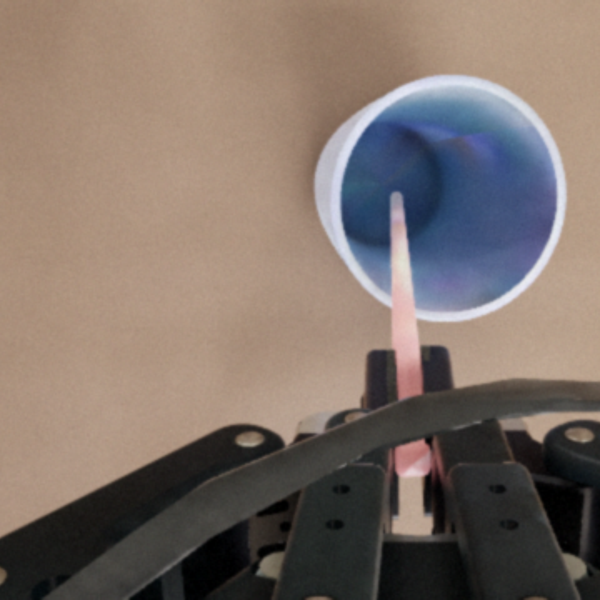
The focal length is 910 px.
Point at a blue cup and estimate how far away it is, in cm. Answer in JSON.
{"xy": [502, 199], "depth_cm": 33.9}
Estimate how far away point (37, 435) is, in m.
0.372
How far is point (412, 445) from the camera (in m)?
0.165
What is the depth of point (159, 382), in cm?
38.1
